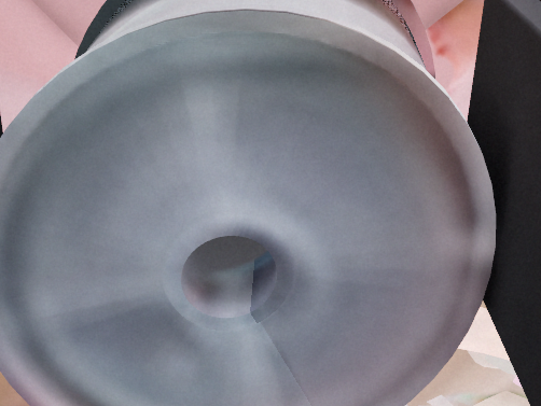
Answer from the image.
Q: Camera-to-surface at (x=49, y=367) range?
A. 78 mm
B. 36 mm
A: A.
Q: how far away is the surface at (x=78, y=38) from the camera in this shot
A. 168 mm
B. 40 mm
C. 82 mm
A: A.
Q: Would the thread spool at pixel (x=221, y=145) be more than 86 mm from the camera in this shot?
A. No
B. Yes
A: A.
